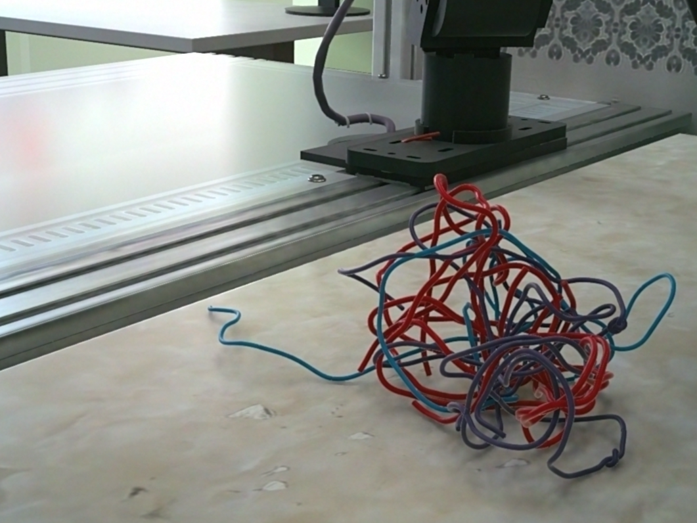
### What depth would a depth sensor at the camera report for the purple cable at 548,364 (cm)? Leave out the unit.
37.3

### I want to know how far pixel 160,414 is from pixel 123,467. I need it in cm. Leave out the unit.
4.3

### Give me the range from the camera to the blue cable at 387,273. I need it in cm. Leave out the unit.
43.0

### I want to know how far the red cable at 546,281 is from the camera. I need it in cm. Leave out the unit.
44.3

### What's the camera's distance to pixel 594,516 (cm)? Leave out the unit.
36.8

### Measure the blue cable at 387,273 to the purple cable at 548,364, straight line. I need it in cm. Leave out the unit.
8.0

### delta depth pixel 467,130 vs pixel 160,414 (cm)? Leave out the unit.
39.9

